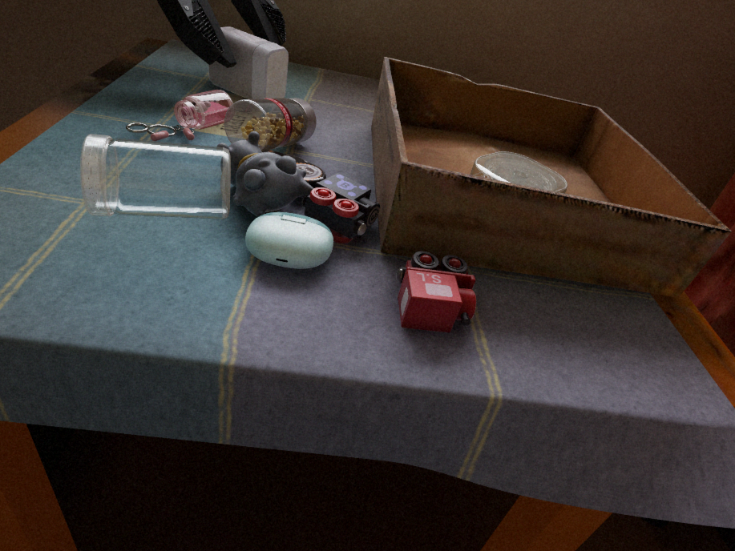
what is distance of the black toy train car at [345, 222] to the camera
approx. 0.360 meters
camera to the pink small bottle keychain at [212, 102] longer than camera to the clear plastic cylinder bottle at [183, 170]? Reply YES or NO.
YES
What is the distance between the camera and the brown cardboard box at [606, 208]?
approx. 0.338 meters
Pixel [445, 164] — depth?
approx. 0.484 meters
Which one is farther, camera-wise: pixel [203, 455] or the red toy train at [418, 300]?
pixel [203, 455]
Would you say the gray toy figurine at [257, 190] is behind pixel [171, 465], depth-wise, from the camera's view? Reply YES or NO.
NO
